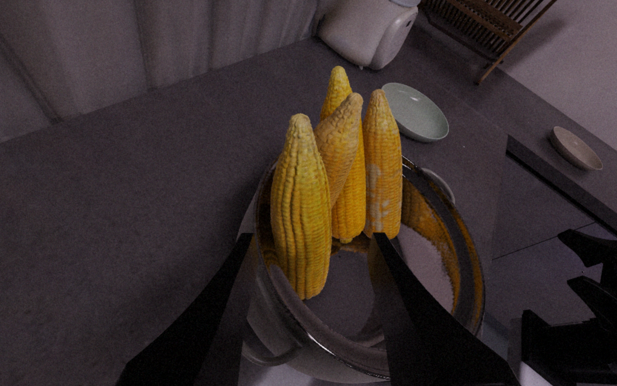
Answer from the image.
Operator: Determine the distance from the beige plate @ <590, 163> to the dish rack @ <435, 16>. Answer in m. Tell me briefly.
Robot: The distance is about 0.817 metres.
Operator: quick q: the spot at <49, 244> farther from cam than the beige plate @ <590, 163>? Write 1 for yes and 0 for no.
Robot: 0
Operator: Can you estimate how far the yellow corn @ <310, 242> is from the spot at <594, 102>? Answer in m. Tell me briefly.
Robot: Best guess: 1.576 metres.
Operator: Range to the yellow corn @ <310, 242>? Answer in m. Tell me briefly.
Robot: That's 0.204 metres.
